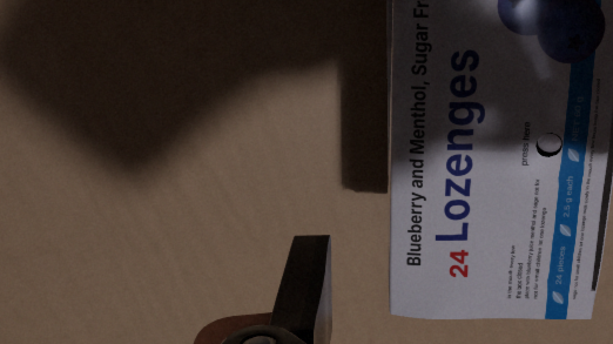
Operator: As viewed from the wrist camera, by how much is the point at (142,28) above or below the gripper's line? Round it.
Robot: Up 0.02 m
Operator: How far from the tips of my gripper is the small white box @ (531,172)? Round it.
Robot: 0.06 m
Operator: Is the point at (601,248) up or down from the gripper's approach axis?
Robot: Down
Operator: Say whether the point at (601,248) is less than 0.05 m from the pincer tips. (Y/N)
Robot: N
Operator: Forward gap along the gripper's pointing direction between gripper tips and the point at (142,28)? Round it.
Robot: 0.15 m
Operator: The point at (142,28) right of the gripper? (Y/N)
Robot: N
